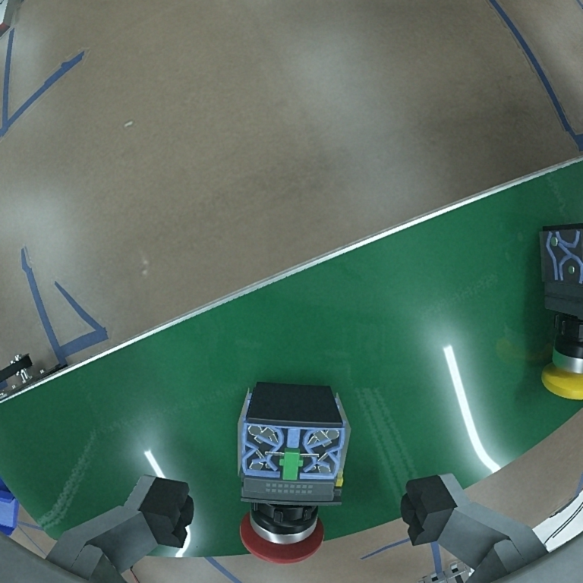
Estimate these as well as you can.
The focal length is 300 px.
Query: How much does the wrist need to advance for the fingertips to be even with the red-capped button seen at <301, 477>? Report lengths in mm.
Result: 9
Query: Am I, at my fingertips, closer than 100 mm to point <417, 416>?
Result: yep
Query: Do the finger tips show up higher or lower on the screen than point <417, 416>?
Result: lower
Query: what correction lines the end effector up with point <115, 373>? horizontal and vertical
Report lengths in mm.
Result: left: 83 and up: 21
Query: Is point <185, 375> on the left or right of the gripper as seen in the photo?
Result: left
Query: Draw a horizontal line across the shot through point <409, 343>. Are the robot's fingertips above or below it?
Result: below
